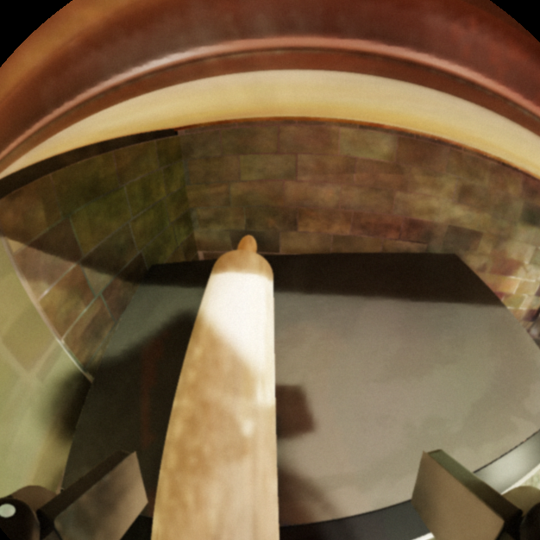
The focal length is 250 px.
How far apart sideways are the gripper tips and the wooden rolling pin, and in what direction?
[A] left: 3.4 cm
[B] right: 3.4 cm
A
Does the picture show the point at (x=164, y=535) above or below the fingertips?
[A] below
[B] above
A
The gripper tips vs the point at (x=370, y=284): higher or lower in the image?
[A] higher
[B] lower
B
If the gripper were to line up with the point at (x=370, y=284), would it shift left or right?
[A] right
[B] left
A
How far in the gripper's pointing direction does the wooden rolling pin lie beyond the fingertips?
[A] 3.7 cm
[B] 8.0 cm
A
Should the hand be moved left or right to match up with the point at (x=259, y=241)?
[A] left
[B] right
A
